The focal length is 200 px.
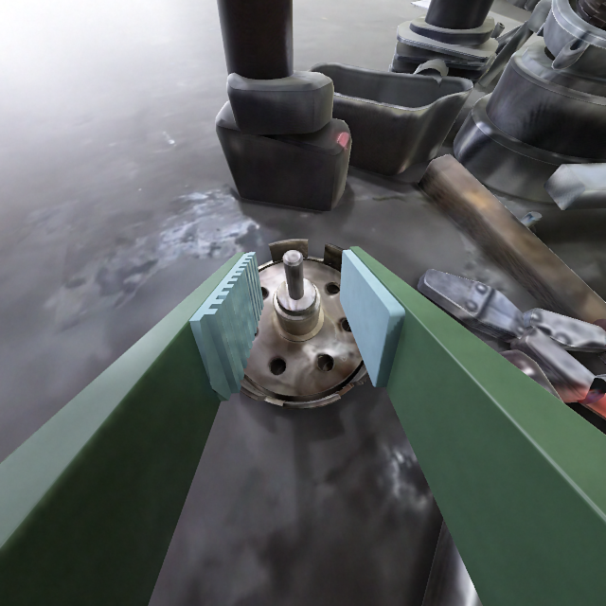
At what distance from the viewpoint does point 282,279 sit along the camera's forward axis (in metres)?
0.170

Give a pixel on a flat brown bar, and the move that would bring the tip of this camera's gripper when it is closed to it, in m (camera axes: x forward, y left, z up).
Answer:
(507,242), offset (0.100, -0.190, 0.045)

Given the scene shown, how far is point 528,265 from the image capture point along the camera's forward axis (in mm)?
173

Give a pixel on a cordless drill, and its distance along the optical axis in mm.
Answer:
(273, 132), 170 mm

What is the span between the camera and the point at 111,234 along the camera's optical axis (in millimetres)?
218

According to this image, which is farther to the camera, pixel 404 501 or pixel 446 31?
pixel 446 31

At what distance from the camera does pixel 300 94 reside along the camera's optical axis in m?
0.148

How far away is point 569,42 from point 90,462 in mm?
362

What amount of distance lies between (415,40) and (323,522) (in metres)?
0.474

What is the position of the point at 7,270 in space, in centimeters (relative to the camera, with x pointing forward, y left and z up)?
(19.9, 29.9, 3.3)

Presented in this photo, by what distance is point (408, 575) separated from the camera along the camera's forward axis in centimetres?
10.6

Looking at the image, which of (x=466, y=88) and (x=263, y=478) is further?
(x=466, y=88)

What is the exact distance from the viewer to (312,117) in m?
0.160

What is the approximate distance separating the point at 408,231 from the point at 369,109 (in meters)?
0.134

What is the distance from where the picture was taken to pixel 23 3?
2.393ft

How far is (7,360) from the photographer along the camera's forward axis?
160 millimetres

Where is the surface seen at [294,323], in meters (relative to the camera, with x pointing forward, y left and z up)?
(0.121, 0.005, -0.013)

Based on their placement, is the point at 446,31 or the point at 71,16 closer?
the point at 446,31

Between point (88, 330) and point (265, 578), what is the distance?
21.6 centimetres
